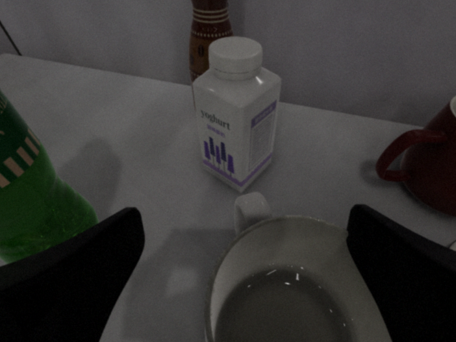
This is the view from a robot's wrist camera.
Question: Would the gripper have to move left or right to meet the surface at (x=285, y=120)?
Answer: Right.

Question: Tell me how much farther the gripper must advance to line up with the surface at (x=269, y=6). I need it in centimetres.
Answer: Approximately 23.2 cm.

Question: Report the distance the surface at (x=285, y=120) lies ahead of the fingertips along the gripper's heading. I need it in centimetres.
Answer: Approximately 22.5 cm.

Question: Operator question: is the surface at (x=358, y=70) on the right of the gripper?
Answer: Yes.

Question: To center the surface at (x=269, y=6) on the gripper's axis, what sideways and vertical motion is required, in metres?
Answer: 0.026 m to the right and 0.131 m up.

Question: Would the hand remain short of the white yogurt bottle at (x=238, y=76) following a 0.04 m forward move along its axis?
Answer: Yes.

